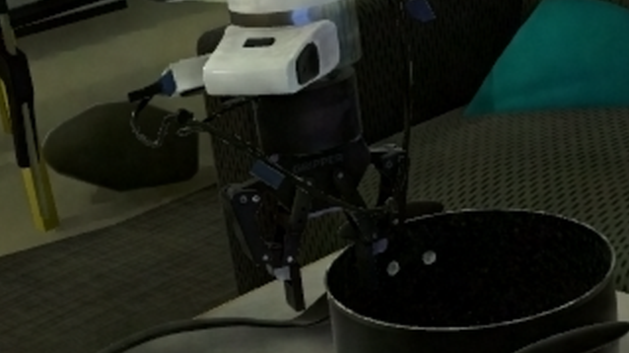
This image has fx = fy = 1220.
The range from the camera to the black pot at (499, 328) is 84.7 centimeters.
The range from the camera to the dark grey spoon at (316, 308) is 116.1 centimeters.
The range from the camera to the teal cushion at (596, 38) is 167.3 centimeters.
